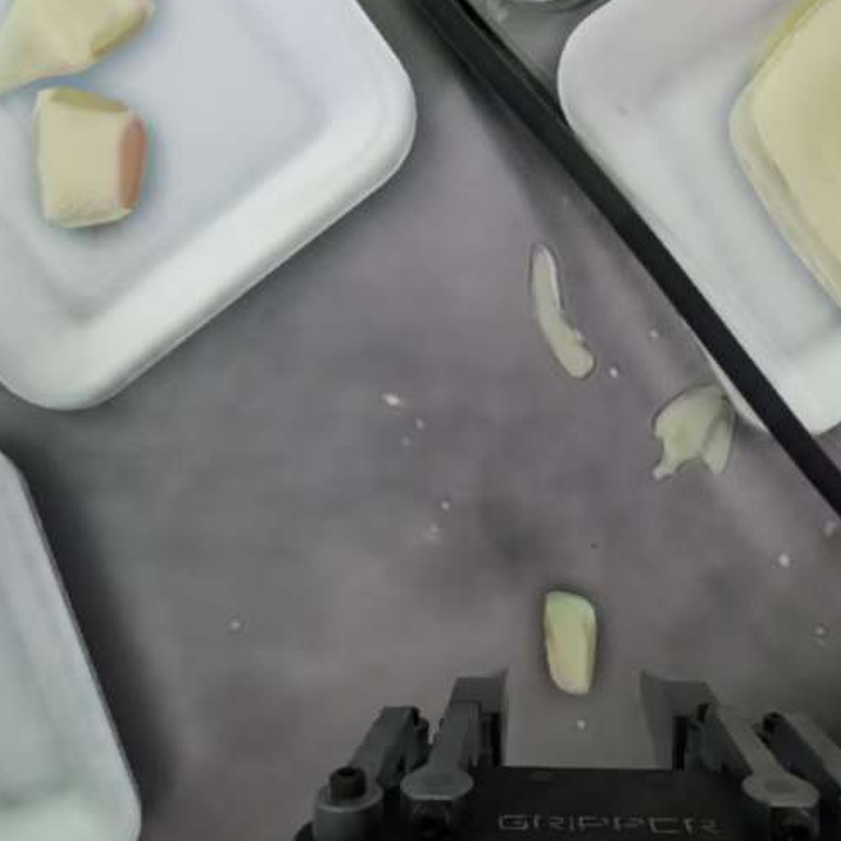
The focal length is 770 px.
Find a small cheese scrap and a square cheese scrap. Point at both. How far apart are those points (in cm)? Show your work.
Small cheese scrap: pixel (574, 612), depth: about 26.4 cm
Square cheese scrap: pixel (74, 133), depth: about 22.5 cm
Offset across the image: about 20.9 cm
Depth offset = 26.4 - 22.5 = 3.9 cm
Total distance = sqrt(offset across the image^2 + depth offset^2) = sqrt(20.9^2 + 3.9^2) = 21.3 cm
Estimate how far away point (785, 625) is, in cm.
27.7
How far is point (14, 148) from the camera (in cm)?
23.2
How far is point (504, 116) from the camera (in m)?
0.24
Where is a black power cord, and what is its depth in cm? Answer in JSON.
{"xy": [603, 198], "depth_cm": 22.0}
